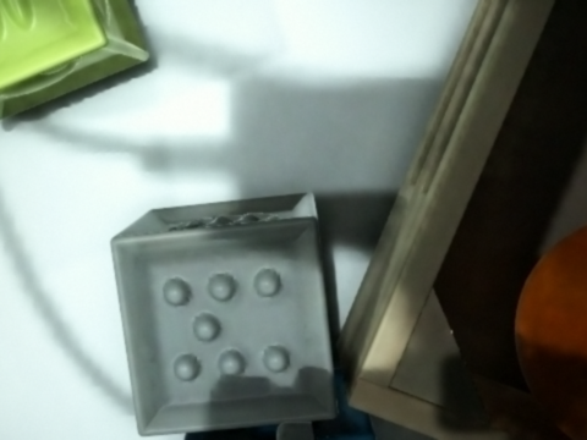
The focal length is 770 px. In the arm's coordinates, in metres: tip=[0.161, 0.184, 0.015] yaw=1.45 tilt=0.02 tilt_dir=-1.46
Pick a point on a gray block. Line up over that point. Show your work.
Gray block: pixel (252, 317)
Going straight down, the gripper lands at: (418, 384)
Error right in the image ≈ -0.043 m
Error up in the image ≈ 0.018 m
Image right, in the arm's axes = (cos(yaw), sin(yaw)) = (cos(1.45), sin(1.45)) = (0.121, 0.993)
Image up, in the arm's axes = (-sin(yaw), cos(yaw)) = (-0.993, 0.121)
Move = error right × image right + error up × image up = -0.043 × (0.121, 0.993) + 0.018 × (-0.993, 0.121) = (-0.023, -0.041) m
Target = tip + move = (0.161, 0.184) + (-0.023, -0.041) = (0.138, 0.143) m
Length of the move = √((-0.023)² + (-0.041)²) = 0.047 m
Lined up already (within 0.02 m)? 0.047 ≥ 0.02, so no
